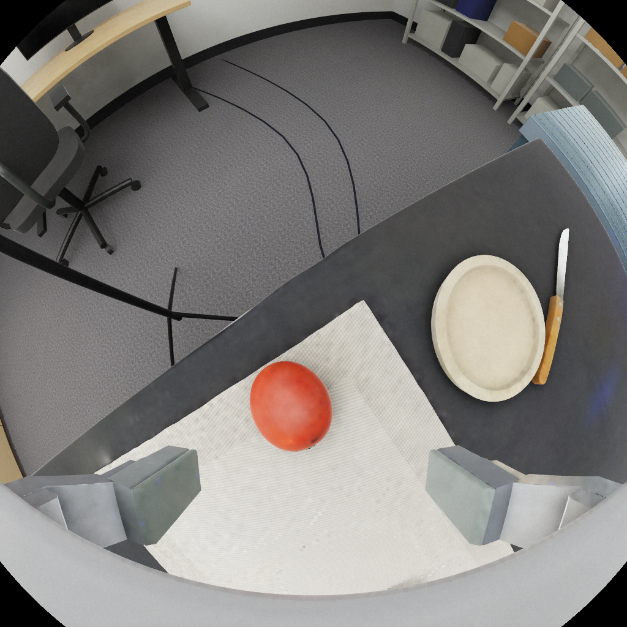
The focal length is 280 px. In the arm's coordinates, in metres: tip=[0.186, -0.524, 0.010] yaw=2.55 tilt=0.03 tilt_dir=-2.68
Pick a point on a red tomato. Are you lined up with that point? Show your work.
Red tomato: pixel (289, 416)
Spot straight below the gripper: (311, 427)
Offset right in the picture ≈ -0.012 m
Offset up in the picture ≈ 0.007 m
Picture right, in the arm's axes = (cos(yaw), sin(yaw)) = (cos(2.55), sin(2.55)) = (-0.830, 0.558)
Picture up, in the arm's axes = (-sin(yaw), cos(yaw)) = (-0.558, -0.830)
Move = offset right × picture right + offset up × picture up = -0.012 × (-0.830, 0.558) + 0.007 × (-0.558, -0.830) = (0.006, -0.013) m
Target = tip + move = (0.186, -0.524) + (0.006, -0.013) = (0.192, -0.537) m
Length of the move = √(0.006² + (-0.013)²) = 0.014 m
Lined up (within 0.02 m)? 0.014 < 0.02, so yes
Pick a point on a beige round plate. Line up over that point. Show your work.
Beige round plate: pixel (499, 357)
Spot straight below the gripper: (311, 427)
Offset right in the picture ≈ 0.164 m
Offset up in the picture ≈ 0.036 m
Picture right, in the arm's axes = (cos(yaw), sin(yaw)) = (cos(2.55), sin(2.55)) = (-0.830, 0.558)
Picture up, in the arm's axes = (-sin(yaw), cos(yaw)) = (-0.558, -0.830)
Move = offset right × picture right + offset up × picture up = 0.164 × (-0.830, 0.558) + 0.036 × (-0.558, -0.830) = (-0.156, 0.062) m
Target = tip + move = (0.186, -0.524) + (-0.156, 0.062) = (0.030, -0.462) m
Length of the move = √((-0.156)² + 0.062²) = 0.168 m
Lined up before moving (within 0.02 m)? 0.168 ≥ 0.02, so no
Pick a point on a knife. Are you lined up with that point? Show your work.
Knife: pixel (545, 362)
Spot straight below the gripper: (311, 427)
Offset right in the picture ≈ 0.223 m
Offset up in the picture ≈ 0.026 m
Picture right, in the arm's axes = (cos(yaw), sin(yaw)) = (cos(2.55), sin(2.55)) = (-0.830, 0.558)
Picture up, in the arm's axes = (-sin(yaw), cos(yaw)) = (-0.558, -0.830)
Move = offset right × picture right + offset up × picture up = 0.223 × (-0.830, 0.558) + 0.026 × (-0.558, -0.830) = (-0.200, 0.103) m
Target = tip + move = (0.186, -0.524) + (-0.200, 0.103) = (-0.014, -0.421) m
Length of the move = √((-0.200)² + 0.103²) = 0.225 m
Lined up (within 0.02 m)? 0.225 ≥ 0.02, so no
